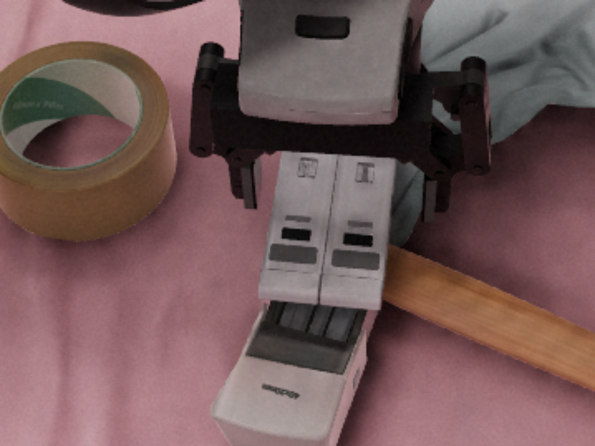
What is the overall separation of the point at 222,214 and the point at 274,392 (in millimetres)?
144

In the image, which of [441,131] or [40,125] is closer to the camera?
[441,131]

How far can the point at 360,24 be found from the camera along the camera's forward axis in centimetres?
58.4

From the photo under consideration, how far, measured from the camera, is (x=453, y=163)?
727 millimetres

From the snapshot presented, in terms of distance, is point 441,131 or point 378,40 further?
point 441,131

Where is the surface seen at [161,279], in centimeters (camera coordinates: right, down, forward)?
(-7.4, 3.1, 79.9)

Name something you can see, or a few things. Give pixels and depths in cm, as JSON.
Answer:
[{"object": "long flat white slab", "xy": [322, 231], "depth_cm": 75.2}]

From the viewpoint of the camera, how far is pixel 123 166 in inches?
30.92

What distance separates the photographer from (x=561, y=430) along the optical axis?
0.740 m

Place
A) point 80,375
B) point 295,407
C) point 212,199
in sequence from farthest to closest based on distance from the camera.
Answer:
point 212,199, point 80,375, point 295,407

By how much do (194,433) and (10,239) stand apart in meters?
0.164

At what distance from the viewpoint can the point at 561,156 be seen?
2.761 ft

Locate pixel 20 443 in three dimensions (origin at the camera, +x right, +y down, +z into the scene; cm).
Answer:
(-14.1, 11.2, 74.3)

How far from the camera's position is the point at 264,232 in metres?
0.816

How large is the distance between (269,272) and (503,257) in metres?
0.143

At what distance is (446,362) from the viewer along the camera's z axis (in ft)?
2.509

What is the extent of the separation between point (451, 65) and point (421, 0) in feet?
0.846

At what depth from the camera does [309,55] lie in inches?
22.87
